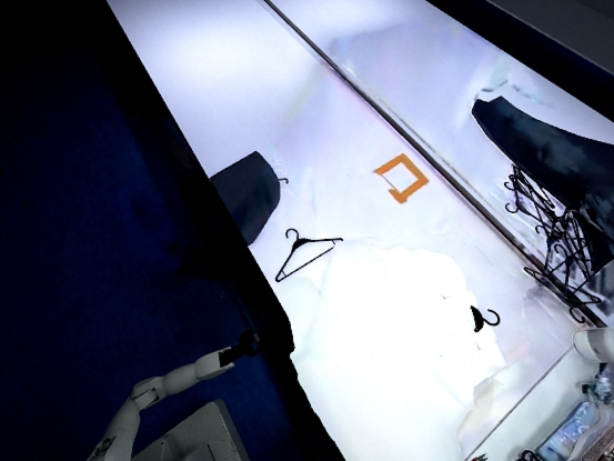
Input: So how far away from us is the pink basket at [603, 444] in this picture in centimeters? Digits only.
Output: 116
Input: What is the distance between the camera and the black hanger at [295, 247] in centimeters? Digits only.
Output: 150
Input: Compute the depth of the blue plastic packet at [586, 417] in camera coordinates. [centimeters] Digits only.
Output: 121
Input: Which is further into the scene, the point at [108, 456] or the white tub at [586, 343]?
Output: white tub at [586, 343]
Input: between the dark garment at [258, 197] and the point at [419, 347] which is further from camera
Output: dark garment at [258, 197]
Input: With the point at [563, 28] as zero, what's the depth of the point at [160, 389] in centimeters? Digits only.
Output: 104
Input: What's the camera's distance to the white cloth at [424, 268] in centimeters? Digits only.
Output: 138
